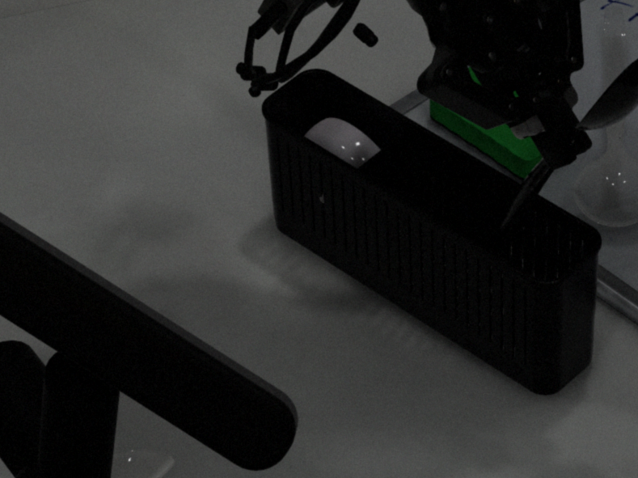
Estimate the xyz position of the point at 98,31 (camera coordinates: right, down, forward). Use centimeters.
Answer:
(-16.9, -15.9, 216.1)

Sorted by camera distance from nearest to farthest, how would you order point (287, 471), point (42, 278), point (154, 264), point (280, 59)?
1. point (42, 278)
2. point (280, 59)
3. point (287, 471)
4. point (154, 264)

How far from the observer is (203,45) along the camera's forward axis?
7.043ft

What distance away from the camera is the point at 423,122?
6.764ft

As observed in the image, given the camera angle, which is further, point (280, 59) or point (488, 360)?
point (488, 360)

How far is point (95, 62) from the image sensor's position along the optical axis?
7.003 feet

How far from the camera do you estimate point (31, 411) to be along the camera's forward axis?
3.767 ft

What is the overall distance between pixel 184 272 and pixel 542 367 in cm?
27.2

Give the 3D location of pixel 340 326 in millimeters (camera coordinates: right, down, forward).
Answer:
(14, 60, 1930)

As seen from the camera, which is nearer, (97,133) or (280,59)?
(280,59)

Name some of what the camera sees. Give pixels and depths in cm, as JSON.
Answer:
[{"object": "black open box", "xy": [504, 320], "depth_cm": 185.6}, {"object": "black spoon", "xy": [636, 86], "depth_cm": 165.9}]

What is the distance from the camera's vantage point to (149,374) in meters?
1.062

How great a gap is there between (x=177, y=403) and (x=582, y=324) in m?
0.828

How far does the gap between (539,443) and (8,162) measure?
46.5 cm

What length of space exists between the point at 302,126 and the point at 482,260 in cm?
20.8

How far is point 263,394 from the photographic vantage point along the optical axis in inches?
41.81

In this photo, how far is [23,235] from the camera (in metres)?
1.065

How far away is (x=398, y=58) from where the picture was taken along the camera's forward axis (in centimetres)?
213.2
